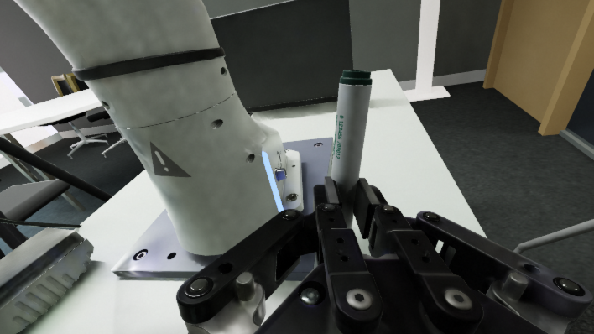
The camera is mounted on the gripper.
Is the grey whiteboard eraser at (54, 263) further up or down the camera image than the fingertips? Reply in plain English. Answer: In the camera image, the grey whiteboard eraser at (54, 263) appears further down.
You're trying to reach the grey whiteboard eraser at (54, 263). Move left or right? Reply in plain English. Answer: Aligning the TCP with the grey whiteboard eraser at (54, 263) requires a shift to the left.
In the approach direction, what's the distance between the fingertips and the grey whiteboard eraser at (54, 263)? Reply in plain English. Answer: Counting only the direction the gripper points, the grey whiteboard eraser at (54, 263) is ahead of the jaw tips by 8.3 centimetres.
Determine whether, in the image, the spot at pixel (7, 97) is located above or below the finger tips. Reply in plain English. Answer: In the image, the spot at pixel (7, 97) is above the finger tips.
